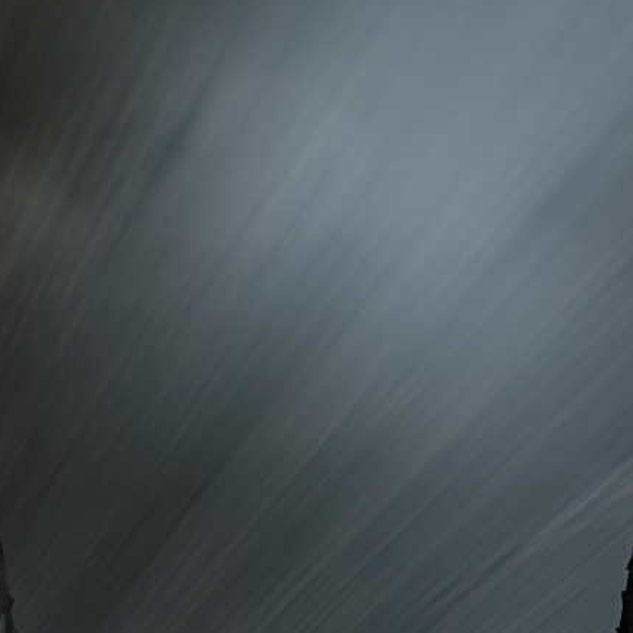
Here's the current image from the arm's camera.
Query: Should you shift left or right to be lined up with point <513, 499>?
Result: Right.
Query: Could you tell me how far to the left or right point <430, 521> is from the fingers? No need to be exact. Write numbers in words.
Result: Six centimetres right.
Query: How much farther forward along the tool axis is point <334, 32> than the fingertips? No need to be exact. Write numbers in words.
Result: Eighteen centimetres.
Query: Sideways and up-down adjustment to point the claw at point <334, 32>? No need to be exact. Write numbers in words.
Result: One centimetre right / five centimetres up.
